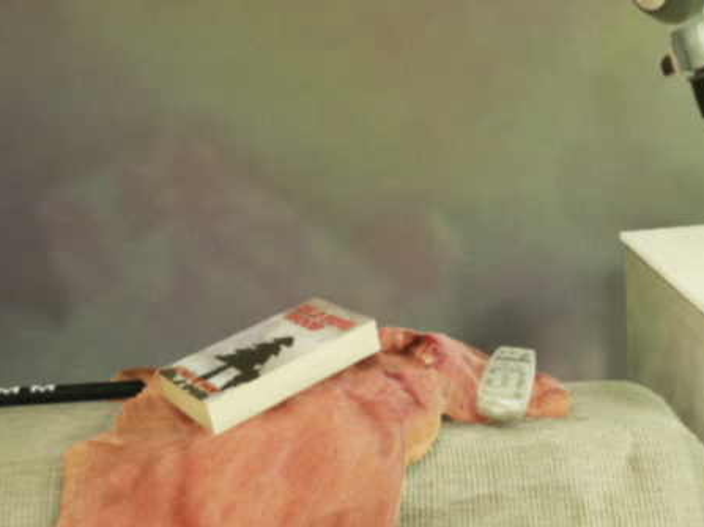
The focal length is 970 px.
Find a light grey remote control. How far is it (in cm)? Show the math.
Position in the image: (512, 379)
Opposite edges: (481, 377), (532, 387)
Apparent size = √((532 - 481)² + (387 - 377)²) = 52 px
Physical size ≈ 4.8 cm
Depth = focal length · physical size / apparent size = 970 · 4.8 / 52 = 89.5 cm
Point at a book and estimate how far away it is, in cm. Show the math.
Position in the image: (200, 384)
Opposite edges: (178, 407), (363, 315)
Apparent size = √((363 - 178)² + (407 - 315)²) = 207 px
Physical size ≈ 18.1 cm
Depth = focal length · physical size / apparent size = 970 · 18.1 / 207 = 84.8 cm
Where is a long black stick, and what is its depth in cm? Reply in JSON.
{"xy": [129, 392], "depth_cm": 97.8}
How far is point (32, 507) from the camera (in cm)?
78.9
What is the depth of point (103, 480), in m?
0.796
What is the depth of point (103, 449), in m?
0.822
